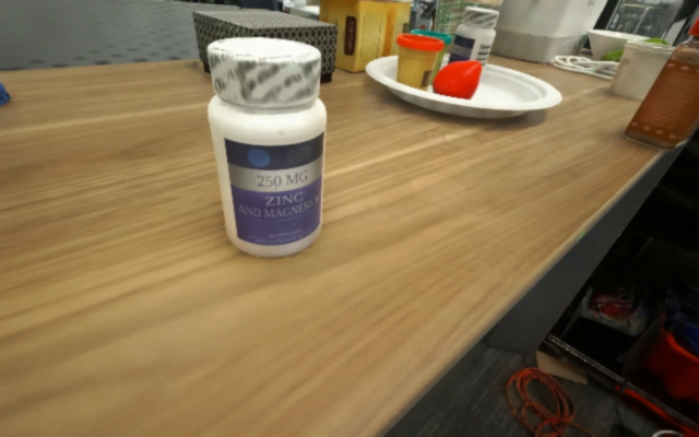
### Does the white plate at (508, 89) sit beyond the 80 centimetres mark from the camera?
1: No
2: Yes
1: No

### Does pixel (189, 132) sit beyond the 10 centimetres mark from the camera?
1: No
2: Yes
2: Yes

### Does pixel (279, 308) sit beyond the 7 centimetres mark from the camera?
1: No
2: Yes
2: Yes

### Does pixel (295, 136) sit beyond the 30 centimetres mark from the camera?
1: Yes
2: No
2: No

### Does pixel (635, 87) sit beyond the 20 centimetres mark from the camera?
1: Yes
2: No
1: Yes

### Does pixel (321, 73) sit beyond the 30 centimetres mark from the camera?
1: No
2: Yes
2: Yes

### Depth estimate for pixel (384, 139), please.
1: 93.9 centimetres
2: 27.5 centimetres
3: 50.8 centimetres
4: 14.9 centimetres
2: 27.5 centimetres

